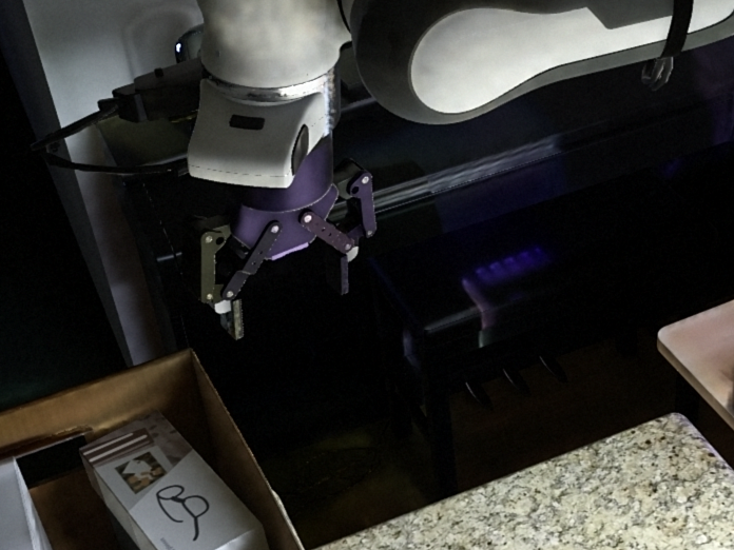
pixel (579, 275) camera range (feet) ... 7.4
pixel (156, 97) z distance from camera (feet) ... 2.8
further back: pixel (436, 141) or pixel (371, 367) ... pixel (371, 367)
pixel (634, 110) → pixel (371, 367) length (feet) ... 2.8
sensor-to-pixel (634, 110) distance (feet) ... 7.1
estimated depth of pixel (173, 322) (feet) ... 7.1
